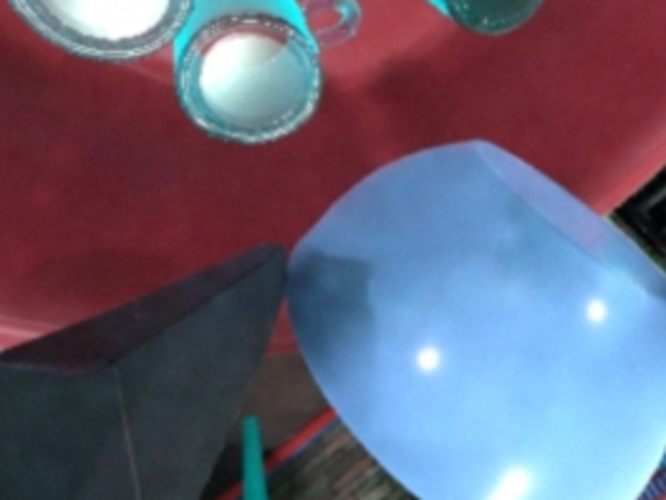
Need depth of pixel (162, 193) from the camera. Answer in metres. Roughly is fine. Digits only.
0.27
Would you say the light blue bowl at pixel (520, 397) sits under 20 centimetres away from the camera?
Yes.
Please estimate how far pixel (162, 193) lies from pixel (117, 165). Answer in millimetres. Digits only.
24
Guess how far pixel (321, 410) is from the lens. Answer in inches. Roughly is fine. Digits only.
77
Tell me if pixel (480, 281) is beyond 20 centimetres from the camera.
No.
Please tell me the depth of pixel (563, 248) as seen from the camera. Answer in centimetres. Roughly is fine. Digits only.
9
